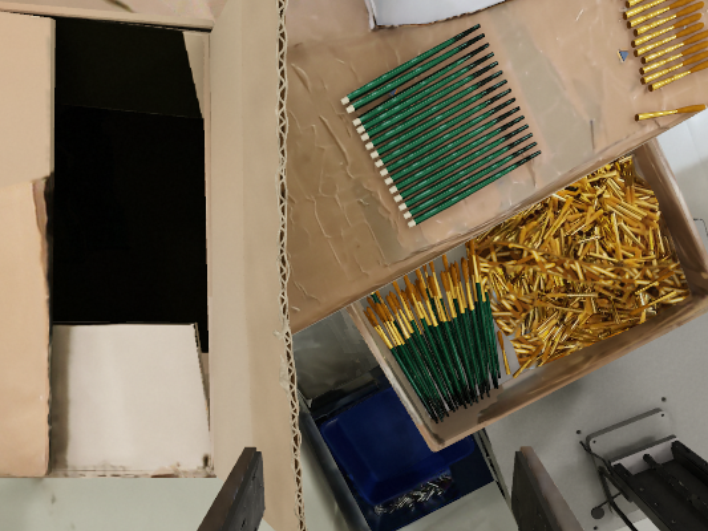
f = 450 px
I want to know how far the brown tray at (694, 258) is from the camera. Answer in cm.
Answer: around 55 cm
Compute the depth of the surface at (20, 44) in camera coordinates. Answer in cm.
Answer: around 24 cm
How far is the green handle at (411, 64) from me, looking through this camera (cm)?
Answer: around 38 cm
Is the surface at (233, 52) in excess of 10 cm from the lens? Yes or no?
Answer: yes
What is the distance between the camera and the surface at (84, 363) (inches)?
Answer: around 11 in
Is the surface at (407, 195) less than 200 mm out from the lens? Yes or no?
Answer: no
